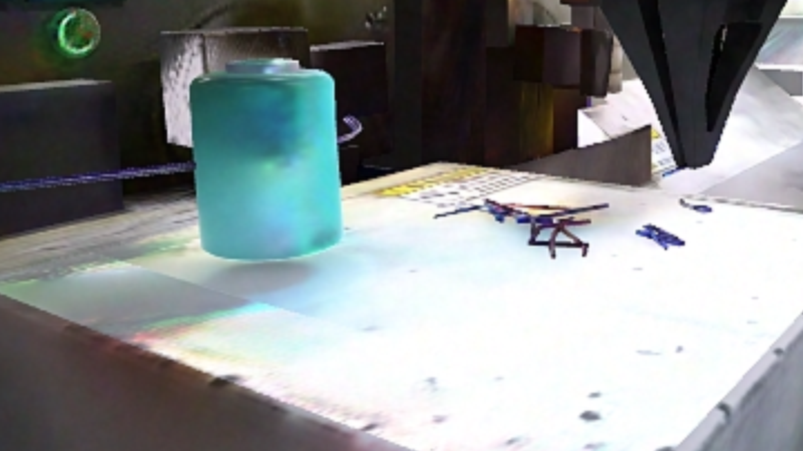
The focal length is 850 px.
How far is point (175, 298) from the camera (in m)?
0.272
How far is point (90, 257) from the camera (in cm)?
31.5
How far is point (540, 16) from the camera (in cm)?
72.2
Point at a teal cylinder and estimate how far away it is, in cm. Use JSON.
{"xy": [286, 199], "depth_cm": 30.4}
